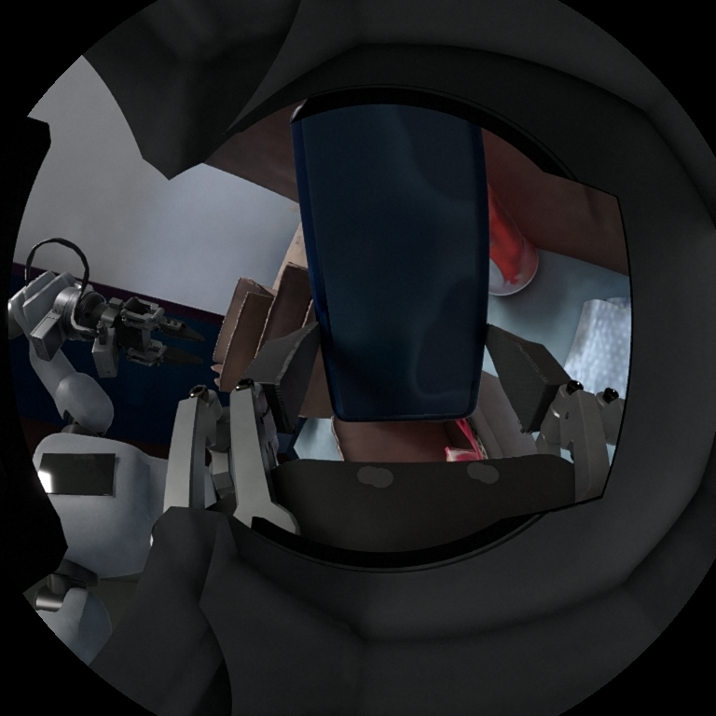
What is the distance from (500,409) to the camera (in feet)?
0.808

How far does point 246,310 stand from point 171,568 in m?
0.512

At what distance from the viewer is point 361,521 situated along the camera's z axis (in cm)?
3.9

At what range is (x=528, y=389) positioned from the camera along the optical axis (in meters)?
0.081

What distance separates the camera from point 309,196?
10.0 cm

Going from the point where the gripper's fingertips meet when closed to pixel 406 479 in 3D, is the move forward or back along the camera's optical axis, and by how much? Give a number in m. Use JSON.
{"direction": "back", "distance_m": 0.087}

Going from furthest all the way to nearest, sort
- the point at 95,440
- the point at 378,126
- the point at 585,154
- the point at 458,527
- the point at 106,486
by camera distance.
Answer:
the point at 95,440
the point at 106,486
the point at 378,126
the point at 458,527
the point at 585,154

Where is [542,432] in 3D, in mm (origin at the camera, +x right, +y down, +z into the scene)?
(57, 23, 72)

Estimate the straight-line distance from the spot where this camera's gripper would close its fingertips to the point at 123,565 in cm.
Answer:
52.2

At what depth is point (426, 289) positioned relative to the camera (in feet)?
0.368

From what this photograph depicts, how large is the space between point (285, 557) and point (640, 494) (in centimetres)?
2.4

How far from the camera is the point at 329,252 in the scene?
110 mm

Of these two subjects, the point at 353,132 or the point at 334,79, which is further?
the point at 353,132

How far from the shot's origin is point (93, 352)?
0.736 ft

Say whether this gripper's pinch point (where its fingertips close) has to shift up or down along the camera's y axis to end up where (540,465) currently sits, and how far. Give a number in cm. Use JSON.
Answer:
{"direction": "down", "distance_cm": 3.8}

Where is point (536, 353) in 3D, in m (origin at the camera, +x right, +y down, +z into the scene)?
(0.062, -0.001, 0.085)

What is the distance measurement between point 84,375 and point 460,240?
2.357 feet

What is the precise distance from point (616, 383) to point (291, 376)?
0.295 metres

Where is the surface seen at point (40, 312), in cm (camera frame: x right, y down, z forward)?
(-44.8, -6.4, 21.1)

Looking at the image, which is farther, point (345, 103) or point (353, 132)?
point (353, 132)

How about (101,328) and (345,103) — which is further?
(101,328)

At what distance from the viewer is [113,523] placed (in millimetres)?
246

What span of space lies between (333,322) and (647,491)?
12.0 cm

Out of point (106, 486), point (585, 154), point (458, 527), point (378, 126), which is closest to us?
point (585, 154)

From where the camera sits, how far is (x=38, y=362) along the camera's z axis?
32.9 centimetres

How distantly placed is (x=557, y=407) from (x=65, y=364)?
2.542 feet

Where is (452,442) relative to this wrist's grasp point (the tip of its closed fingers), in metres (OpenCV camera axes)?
(0.110, 0.134, 0.231)
